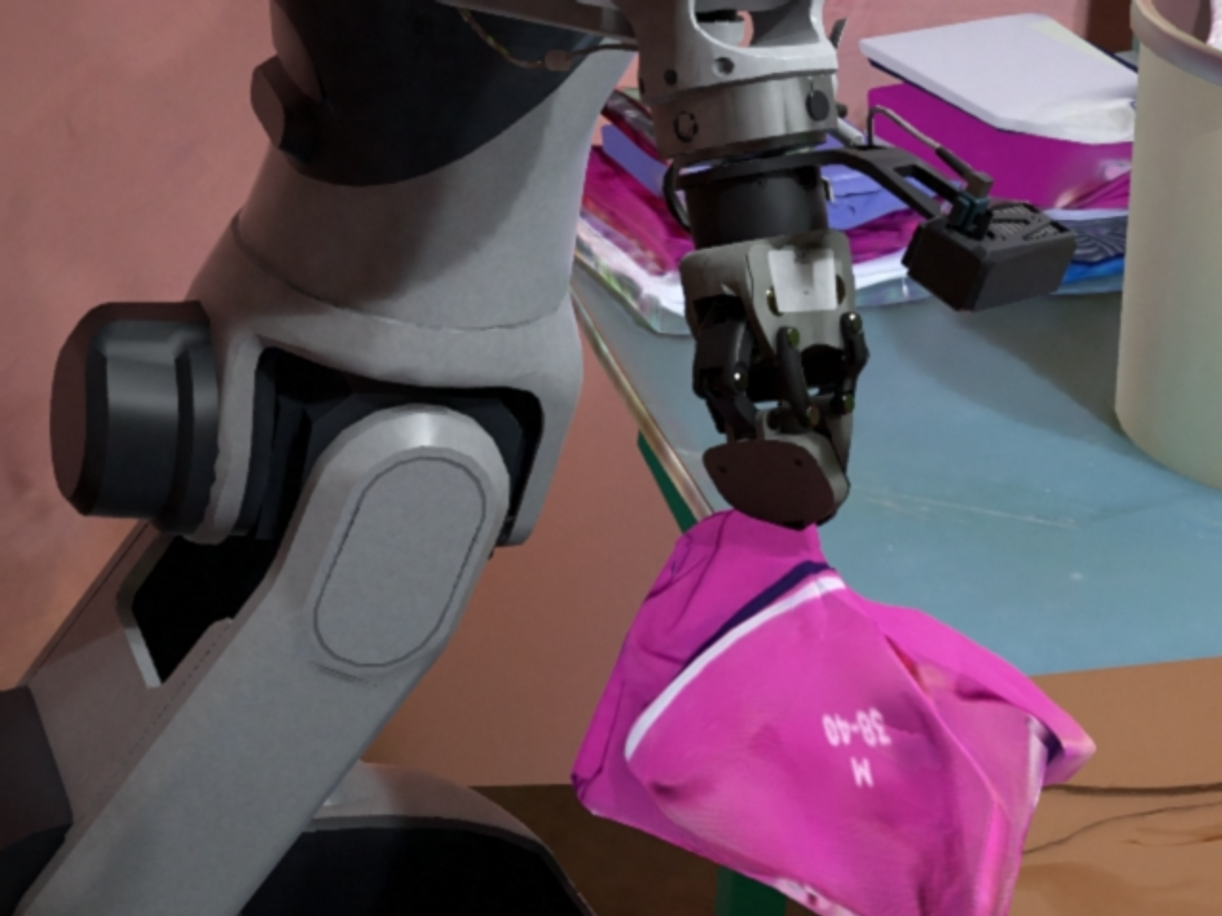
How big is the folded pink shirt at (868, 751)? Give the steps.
Physical span ≈ 19.1 cm
Opposite edges: (627, 631), (1028, 831)
Span in pixels = √((1028 − 627)² + (831 − 631)²) = 448 px
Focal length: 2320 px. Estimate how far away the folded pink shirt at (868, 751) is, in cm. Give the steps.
Depth = focal length × physical span ÷ span in pixels = 2320 × 19.1 ÷ 448 = 98.9 cm
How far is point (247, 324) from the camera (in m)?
1.463
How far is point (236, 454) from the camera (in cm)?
147.9
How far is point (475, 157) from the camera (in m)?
1.402
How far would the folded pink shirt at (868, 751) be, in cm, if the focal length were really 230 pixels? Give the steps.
Depth = focal length × physical span ÷ span in pixels = 230 × 19.1 ÷ 448 = 9.8 cm
